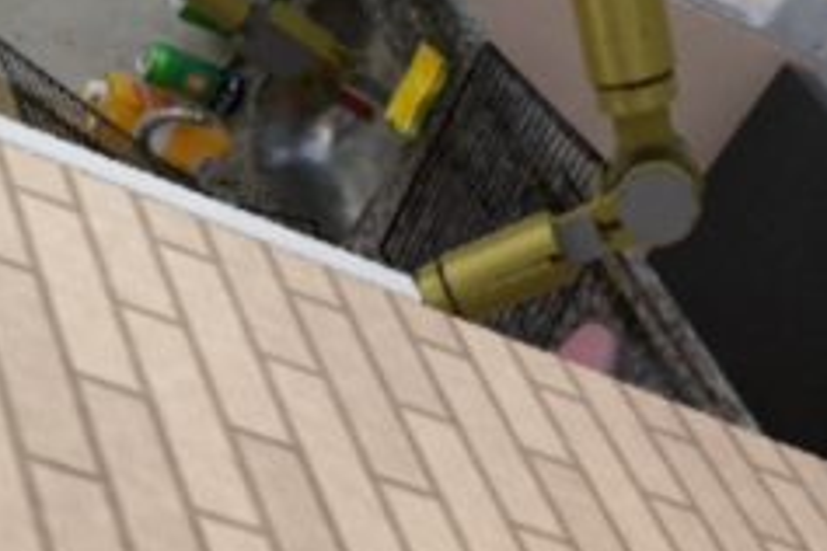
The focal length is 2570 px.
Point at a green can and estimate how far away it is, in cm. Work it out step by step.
Position in the image: (193, 74)
Edges: (136, 56), (243, 100)
Size in pixels = √((243 − 136)² + (100 − 56)²) = 116 px
Real size ≈ 16.3 cm
Distance from the camera = focal length × real size ÷ size in pixels = 2570 × 16.3 ÷ 116 = 361.1 cm
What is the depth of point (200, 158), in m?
3.62
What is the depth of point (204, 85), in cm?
358.3
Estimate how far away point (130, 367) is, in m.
1.71
